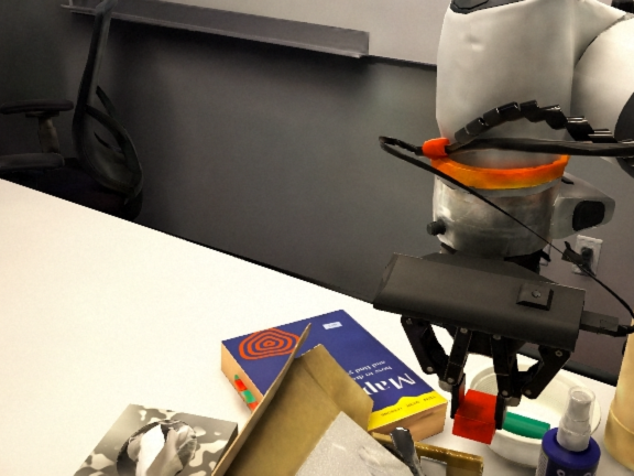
<question>Can you measure the red block near (472, 418) to the surface at (602, 462)? Measure in centimeters. A rough figure will do.</question>
<answer>31 centimeters</answer>
<question>Can you measure the surface at (593, 236) to the spray bottle cap near (572, 417)? Measure in centimeters. A rough figure will do.</question>
<answer>151 centimeters</answer>
<question>Can you measure the surface at (318, 57) to the surface at (201, 288)? Measure in centimeters. A rough figure will do.</question>
<answer>131 centimeters</answer>
